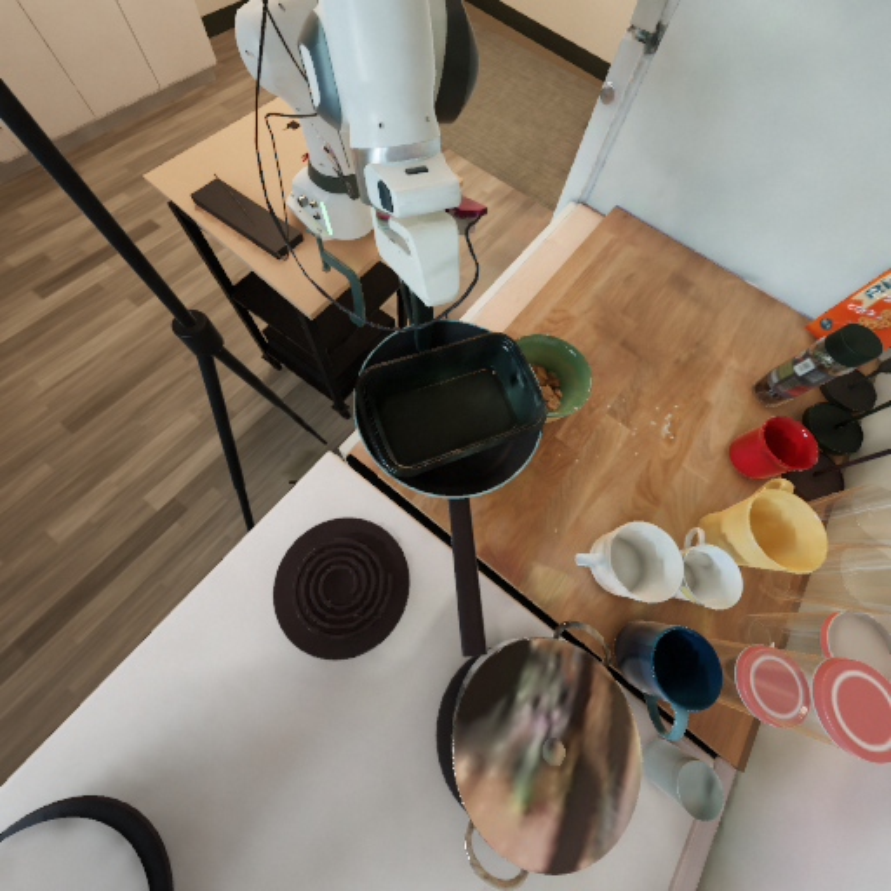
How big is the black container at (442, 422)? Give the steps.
True span ≈ 22.3 cm
Edges: (365, 430), (532, 370)
Apparent span = √((532 − 365)² + (430 − 370)²) = 177 px
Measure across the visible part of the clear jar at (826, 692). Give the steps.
True span ≈ 8.8 cm
Edges: (808, 735), (842, 656)
Apparent span = √((842 − 808)² + (735 − 656)²) = 86 px
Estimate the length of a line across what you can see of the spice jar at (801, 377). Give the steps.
True span ≈ 6.5 cm
Edges: (791, 357), (808, 391)
Apparent span = √((808 − 791)² + (391 − 357)²) = 38 px
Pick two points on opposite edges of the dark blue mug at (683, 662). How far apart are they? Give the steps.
True span ≈ 10.3 cm
Edges: (640, 689), (711, 645)
Apparent span = √((711 − 640)² + (689 − 645)²) = 84 px
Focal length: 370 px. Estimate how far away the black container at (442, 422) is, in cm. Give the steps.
Depth = focal length × true span ÷ apparent span = 370 × 22.3 ÷ 177 = 46.6 cm
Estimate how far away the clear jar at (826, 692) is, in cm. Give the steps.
Depth = focal length × true span ÷ apparent span = 370 × 8.8 ÷ 86 = 37.9 cm
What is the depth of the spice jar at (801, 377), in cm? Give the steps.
Depth = focal length × true span ÷ apparent span = 370 × 6.5 ÷ 38 = 63.3 cm
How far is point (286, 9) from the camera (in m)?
0.549
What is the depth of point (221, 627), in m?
0.505
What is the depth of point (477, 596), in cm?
39.3
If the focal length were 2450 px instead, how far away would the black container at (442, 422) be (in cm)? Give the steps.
Depth = focal length × true span ÷ apparent span = 2450 × 22.3 ÷ 177 = 308.7 cm
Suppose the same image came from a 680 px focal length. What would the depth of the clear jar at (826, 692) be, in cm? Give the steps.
Depth = focal length × true span ÷ apparent span = 680 × 8.8 ÷ 86 = 69.6 cm
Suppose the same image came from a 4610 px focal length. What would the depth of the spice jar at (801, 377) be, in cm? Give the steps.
Depth = focal length × true span ÷ apparent span = 4610 × 6.5 ÷ 38 = 788.6 cm
